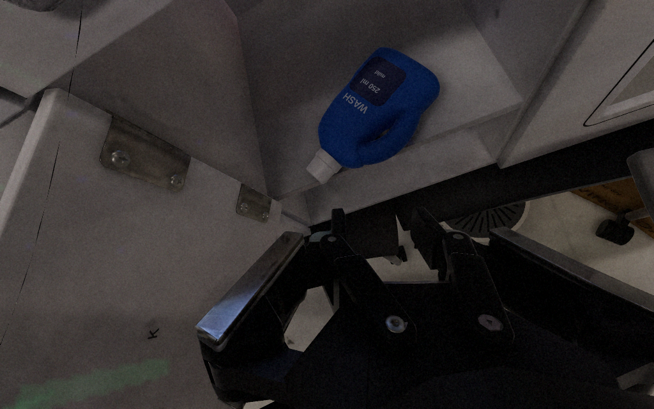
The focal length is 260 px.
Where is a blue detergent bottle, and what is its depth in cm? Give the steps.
Position in the image: (400, 98)
Opposite edges: (338, 162), (417, 62)
Size in pixels = sqrt((417 - 338)^2 + (162 - 62)^2) = 127 px
Physical size ≈ 10.1 cm
Distance = focal length * physical size / size in pixels = 260 * 10.1 / 127 = 20.7 cm
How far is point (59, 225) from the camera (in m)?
0.109
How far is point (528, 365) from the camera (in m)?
0.066
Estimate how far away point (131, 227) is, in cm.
13.5
